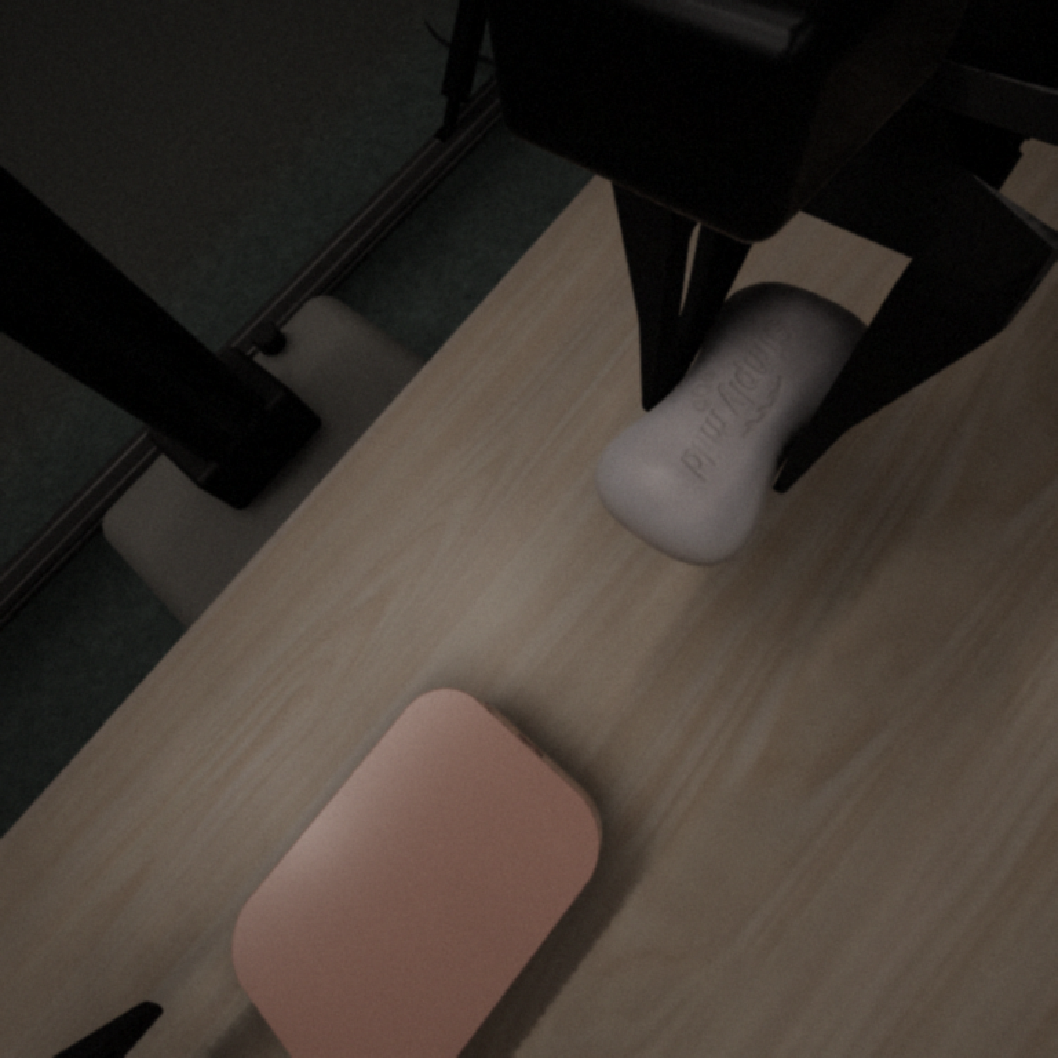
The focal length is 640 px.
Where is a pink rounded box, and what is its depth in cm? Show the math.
Position in the image: (427, 834)
Endpoints: (315, 818), (513, 981)
Size in pixels = √((513 − 315)² + (981 − 818)²) = 256 px
Actual size ≈ 8.7 cm
Depth = focal length × actual size / size in pixels = 640 × 8.7 / 256 = 21.8 cm
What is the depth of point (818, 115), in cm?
6.1
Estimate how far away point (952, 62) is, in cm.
10.8
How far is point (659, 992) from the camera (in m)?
0.222
